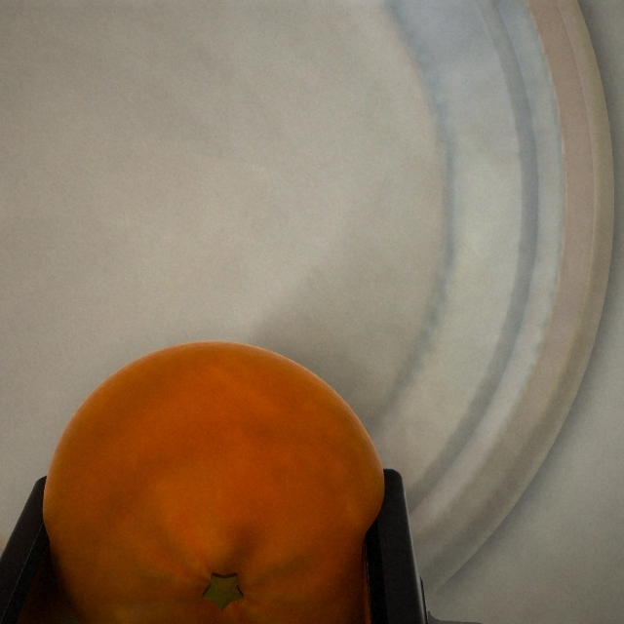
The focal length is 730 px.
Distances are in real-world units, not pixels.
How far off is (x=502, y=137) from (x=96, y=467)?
4.35 inches

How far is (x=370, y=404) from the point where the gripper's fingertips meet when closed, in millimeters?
58

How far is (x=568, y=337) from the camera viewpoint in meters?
0.154

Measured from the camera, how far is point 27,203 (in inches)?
6.68

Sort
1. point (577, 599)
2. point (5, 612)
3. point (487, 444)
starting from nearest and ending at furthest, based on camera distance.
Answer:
point (5, 612) → point (487, 444) → point (577, 599)

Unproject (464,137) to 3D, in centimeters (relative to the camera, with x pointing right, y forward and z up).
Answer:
(3.5, 16.7, 4.0)

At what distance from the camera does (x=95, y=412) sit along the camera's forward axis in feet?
0.336

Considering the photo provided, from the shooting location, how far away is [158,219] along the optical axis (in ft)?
0.559

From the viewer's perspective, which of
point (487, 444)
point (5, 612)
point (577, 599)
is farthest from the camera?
point (577, 599)

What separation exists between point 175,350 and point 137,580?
3.3 cm

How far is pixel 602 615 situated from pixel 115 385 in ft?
0.449

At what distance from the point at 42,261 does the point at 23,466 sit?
4.8cm

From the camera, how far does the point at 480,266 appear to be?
16.5 centimetres

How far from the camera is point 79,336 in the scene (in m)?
0.171

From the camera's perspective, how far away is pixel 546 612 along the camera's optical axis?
177mm

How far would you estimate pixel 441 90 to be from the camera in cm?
16.9

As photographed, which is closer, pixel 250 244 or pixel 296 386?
pixel 296 386

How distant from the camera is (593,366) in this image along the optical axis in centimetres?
17.5

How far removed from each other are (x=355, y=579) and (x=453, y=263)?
0.088 m

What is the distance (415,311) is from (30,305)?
0.294 ft

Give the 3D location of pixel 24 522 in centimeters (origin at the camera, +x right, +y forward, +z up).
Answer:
(-4.1, 10.5, -3.0)

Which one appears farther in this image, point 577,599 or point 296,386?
point 577,599

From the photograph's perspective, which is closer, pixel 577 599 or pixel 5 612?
pixel 5 612

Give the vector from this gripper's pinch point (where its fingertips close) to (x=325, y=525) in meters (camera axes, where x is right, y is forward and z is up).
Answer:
(0.016, -0.026, 0.004)

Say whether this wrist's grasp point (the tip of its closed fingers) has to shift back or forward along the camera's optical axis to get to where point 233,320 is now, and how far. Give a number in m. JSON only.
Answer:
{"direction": "forward", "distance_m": 0.049}

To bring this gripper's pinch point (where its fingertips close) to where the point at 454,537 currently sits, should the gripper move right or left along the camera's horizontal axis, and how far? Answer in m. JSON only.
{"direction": "right", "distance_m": 0.045}

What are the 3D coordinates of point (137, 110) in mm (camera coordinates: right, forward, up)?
(-40, 170, 47)
